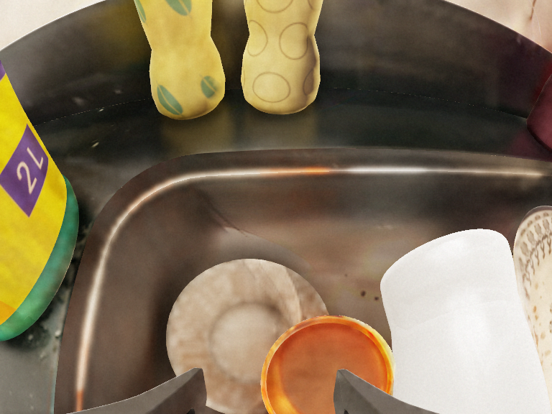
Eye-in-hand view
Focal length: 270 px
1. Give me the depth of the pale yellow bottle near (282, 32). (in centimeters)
13.4 cm
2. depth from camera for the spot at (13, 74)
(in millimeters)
145 mm
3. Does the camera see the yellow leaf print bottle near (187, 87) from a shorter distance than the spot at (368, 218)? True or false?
true
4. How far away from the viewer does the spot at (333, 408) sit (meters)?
0.140 m
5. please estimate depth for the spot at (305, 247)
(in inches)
9.8 in
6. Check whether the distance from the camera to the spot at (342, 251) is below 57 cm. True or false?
true
